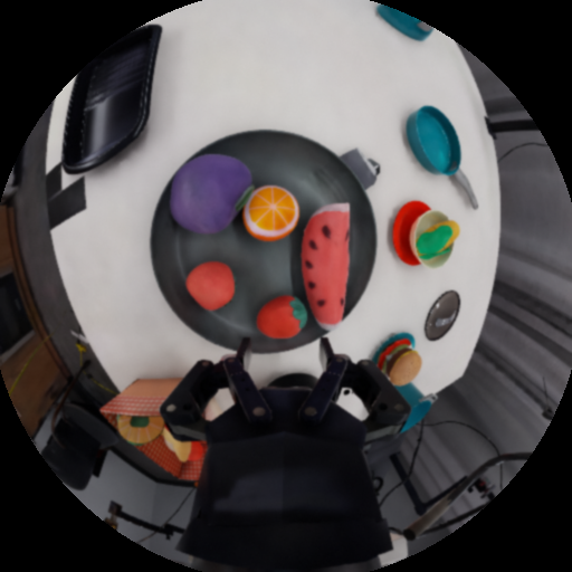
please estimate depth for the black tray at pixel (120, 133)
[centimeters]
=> 14.7 cm
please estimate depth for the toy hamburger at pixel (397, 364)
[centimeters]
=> 27.2 cm
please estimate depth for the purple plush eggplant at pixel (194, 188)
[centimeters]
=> 13.8 cm
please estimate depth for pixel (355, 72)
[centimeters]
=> 16.3 cm
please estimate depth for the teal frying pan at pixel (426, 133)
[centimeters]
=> 20.3 cm
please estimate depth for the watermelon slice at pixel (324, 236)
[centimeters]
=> 18.6 cm
